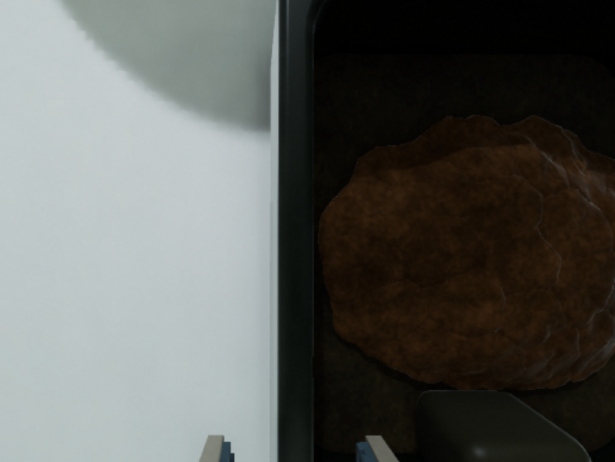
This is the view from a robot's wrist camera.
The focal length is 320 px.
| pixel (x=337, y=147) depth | 0.129 meters. |
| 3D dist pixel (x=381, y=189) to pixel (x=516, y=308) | 0.060 meters. |
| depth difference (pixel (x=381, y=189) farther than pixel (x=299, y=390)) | 0.043 meters. |
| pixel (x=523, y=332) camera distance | 0.124 meters. |
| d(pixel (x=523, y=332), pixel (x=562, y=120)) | 0.086 meters. |
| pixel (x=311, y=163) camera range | 0.081 meters. |
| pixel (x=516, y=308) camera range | 0.124 meters. |
